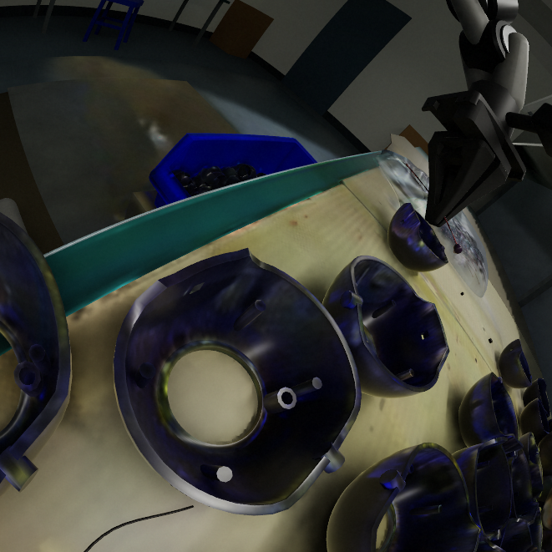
[request] What is the direct line distance between the point at (105, 154) and the dark blue shell @ (422, 486) in cm?
[reply] 138.9
[request] What is the direct line distance between the dark blue housing @ (295, 430) and the point at (113, 243) in cm?
[reply] 9.2
[request] What is the direct line distance between the point at (172, 212) and the point at (448, 268) in cm?
[reply] 35.0
